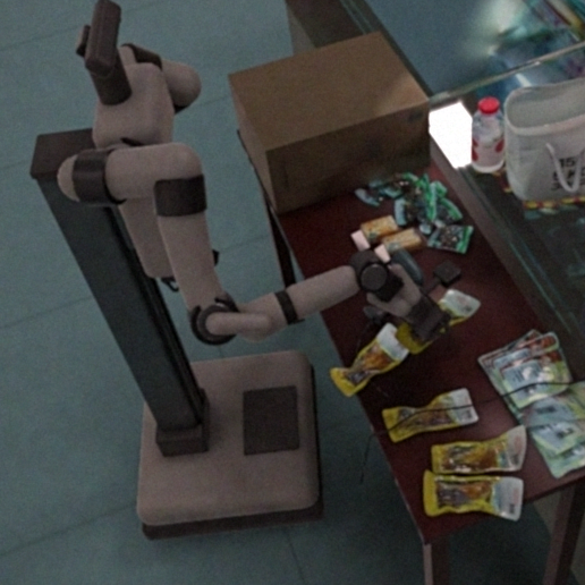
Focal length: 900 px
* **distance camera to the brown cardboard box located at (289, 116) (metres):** 2.0
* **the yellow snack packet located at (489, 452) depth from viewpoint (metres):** 1.7
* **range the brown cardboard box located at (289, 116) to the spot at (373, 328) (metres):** 0.5
